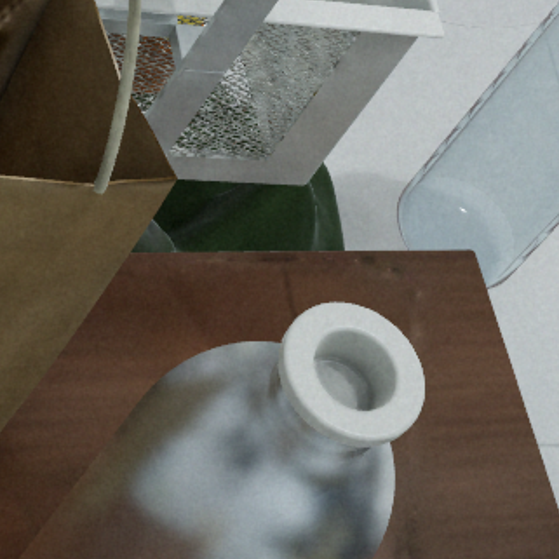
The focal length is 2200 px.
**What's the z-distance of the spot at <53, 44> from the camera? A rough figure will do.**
62 centimetres

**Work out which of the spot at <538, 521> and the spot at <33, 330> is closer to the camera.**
The spot at <33, 330>

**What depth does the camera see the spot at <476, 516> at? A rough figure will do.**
78 centimetres

